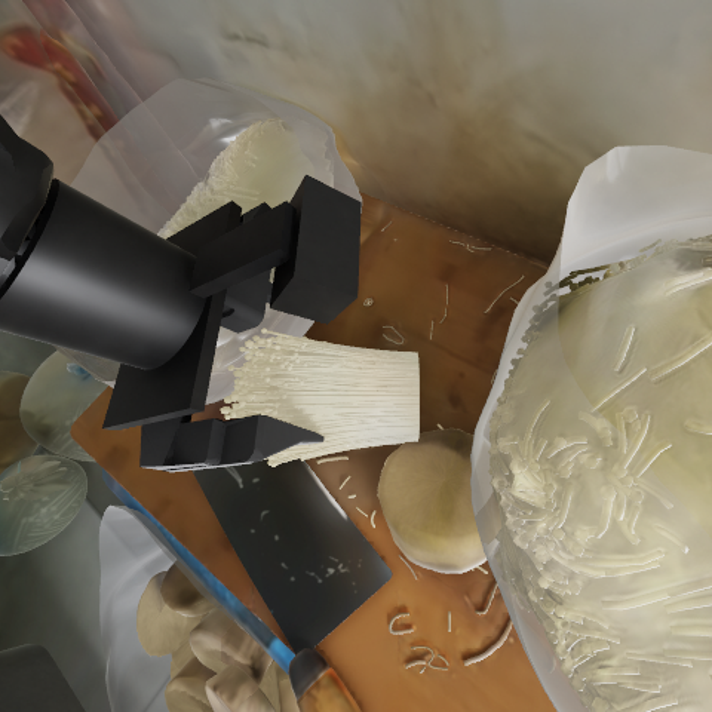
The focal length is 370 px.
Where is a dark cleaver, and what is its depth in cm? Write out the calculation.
Location: (300, 536)
Edge pixels: (262, 597), (373, 547)
Size in the image = sqrt((373 - 262)**2 + (597 - 547)**2) = 122 px
Physical size ~ 8.4 cm
Distance = focal length * physical size / size in the image = 370 * 8.4 / 122 = 25.5 cm
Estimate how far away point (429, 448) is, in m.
0.258
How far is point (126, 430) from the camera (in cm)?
33.4
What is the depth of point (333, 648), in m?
0.245
